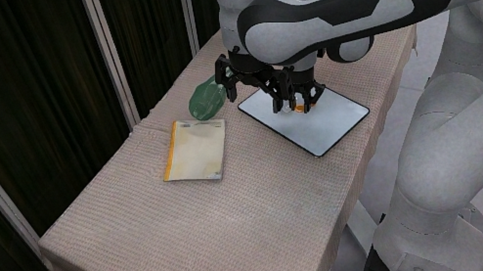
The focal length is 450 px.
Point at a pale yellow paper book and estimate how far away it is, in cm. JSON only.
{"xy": [194, 150], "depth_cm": 122.6}
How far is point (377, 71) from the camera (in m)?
1.343
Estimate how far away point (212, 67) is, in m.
1.481
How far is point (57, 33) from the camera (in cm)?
122.7
